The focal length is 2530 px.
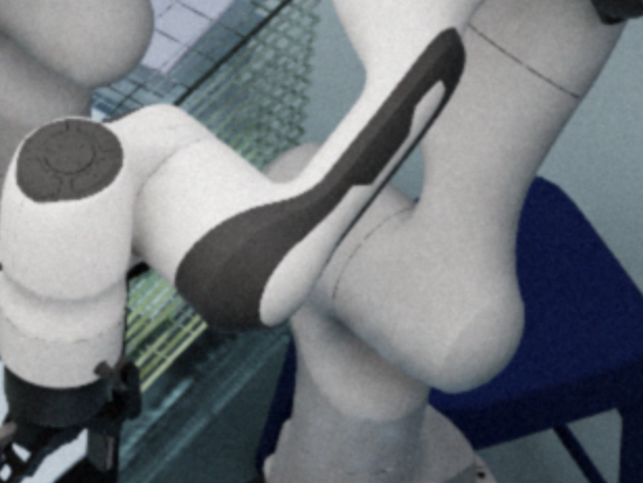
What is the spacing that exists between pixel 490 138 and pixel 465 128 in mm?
20

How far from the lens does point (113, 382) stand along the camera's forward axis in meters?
1.811

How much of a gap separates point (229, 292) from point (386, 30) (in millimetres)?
212

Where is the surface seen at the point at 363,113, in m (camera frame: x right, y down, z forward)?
(0.027, -0.084, 1.681)

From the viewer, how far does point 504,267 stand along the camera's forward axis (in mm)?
1946

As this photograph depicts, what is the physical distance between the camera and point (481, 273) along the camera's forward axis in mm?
1929

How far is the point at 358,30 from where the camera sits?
172.0 centimetres

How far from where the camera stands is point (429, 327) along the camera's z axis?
6.307ft

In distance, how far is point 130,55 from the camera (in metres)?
2.150

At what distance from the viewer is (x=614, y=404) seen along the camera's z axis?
9.382 ft

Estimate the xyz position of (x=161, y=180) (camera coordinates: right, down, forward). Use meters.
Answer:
(-0.105, -0.040, 1.664)

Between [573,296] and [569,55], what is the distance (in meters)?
1.003

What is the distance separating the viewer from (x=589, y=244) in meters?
2.957

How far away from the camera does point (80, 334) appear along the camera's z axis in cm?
167.3

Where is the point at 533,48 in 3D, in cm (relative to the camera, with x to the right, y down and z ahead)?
(15.8, -14.3, 191.5)
